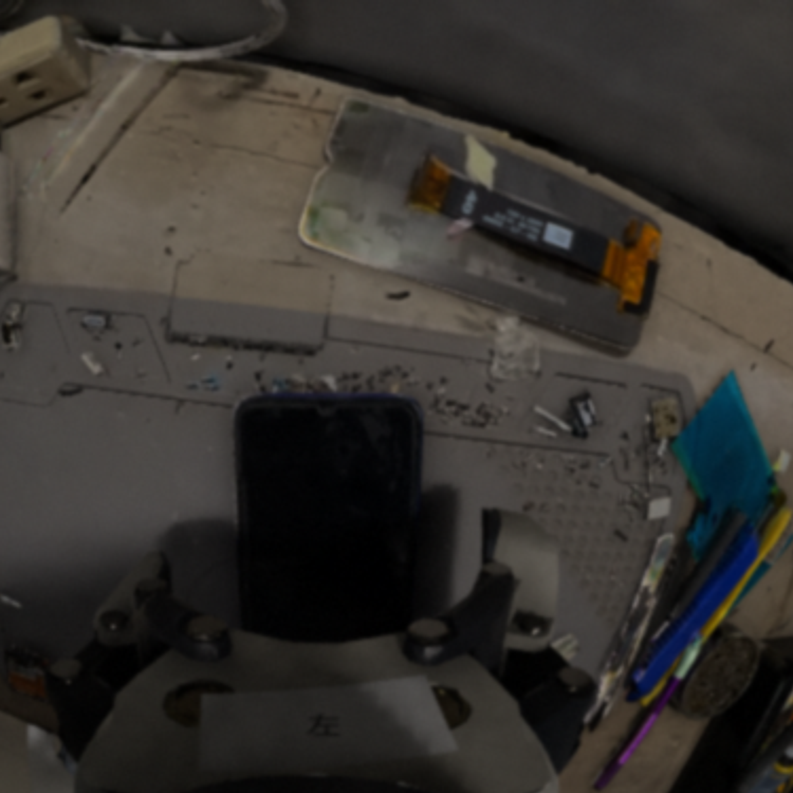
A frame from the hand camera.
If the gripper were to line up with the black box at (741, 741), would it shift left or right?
From what I can see, right.
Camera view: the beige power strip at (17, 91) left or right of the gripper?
left
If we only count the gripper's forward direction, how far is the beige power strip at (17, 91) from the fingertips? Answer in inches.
The beige power strip at (17, 91) is 1.1 in ahead.
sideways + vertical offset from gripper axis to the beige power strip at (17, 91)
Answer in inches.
The alignment correction needed for the beige power strip at (17, 91) in the gripper's frame is 5.4 in left and 7.6 in up.
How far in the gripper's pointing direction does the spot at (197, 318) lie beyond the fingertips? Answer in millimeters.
About 47 mm along the axis.
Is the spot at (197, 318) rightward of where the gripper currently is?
no
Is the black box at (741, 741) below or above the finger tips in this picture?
The black box at (741, 741) appears below the finger tips in the picture.
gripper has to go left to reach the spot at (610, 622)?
no
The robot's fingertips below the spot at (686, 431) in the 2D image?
Yes.
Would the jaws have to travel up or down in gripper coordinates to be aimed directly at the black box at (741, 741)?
In the gripper frame, the vertical direction toward the black box at (741, 741) is down.
